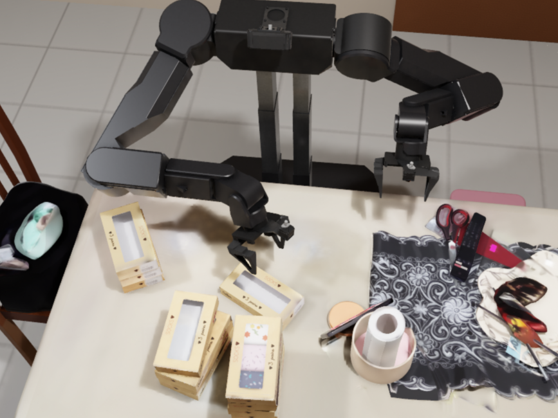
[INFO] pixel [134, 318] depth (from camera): 172 centimeters
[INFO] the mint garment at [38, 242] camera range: 203 centimeters
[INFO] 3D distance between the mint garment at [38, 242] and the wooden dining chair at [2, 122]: 36 centimeters
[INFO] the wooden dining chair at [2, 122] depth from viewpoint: 207 centimeters
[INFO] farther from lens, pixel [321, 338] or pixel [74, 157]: Pixel [74, 157]
